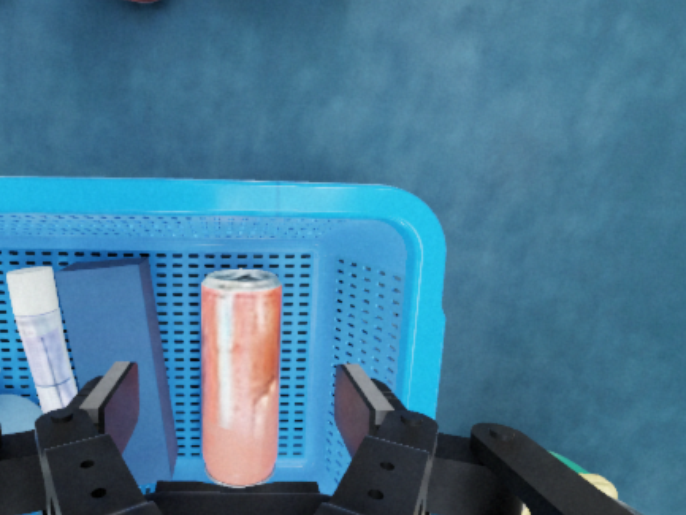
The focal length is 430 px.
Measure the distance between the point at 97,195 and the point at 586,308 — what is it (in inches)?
14.88

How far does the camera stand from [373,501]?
0.229 ft

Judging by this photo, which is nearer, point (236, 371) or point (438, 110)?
point (236, 371)

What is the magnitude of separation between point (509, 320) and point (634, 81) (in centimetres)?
19.4

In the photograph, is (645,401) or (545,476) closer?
(545,476)

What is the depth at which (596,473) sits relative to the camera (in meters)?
0.433

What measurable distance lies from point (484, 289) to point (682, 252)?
15.9 cm

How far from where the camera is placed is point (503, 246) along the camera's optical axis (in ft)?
1.228

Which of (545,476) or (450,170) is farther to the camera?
(450,170)

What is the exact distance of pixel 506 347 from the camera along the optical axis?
389 mm

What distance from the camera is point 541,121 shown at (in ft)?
1.202

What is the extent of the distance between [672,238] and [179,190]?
38.9cm

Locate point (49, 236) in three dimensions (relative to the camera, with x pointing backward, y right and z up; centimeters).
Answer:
(-26.6, -21.0, 1.5)

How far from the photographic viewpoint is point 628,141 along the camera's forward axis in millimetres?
388

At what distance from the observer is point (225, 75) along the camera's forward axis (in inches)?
11.65

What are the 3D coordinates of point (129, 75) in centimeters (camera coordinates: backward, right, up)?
(-27.7, -15.1, 12.6)

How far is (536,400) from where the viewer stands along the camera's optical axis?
1.328 feet
